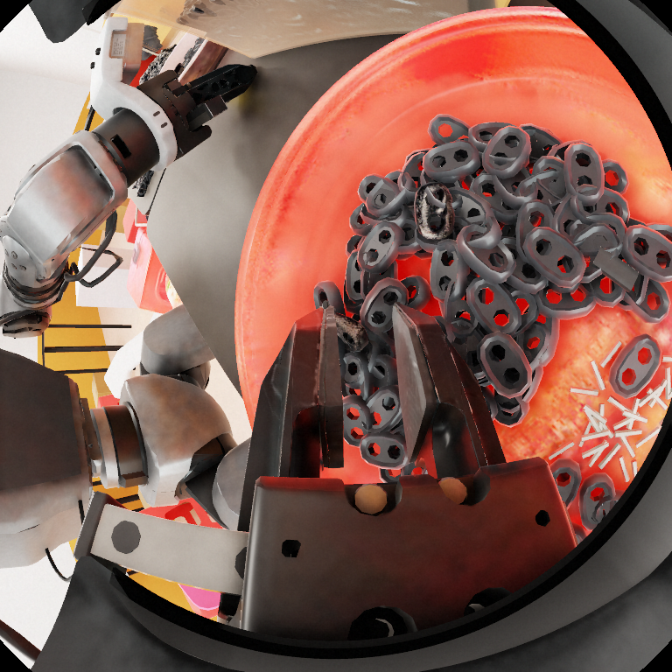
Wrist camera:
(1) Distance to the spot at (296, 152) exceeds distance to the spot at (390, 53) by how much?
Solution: 3.3 cm
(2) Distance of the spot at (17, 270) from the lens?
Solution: 13.5 cm
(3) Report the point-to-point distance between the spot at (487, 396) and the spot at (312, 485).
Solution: 8.0 cm
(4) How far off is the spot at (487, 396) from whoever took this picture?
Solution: 9.2 cm
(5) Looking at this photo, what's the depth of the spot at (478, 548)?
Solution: 2.3 cm
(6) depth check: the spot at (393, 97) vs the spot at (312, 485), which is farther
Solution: the spot at (393, 97)
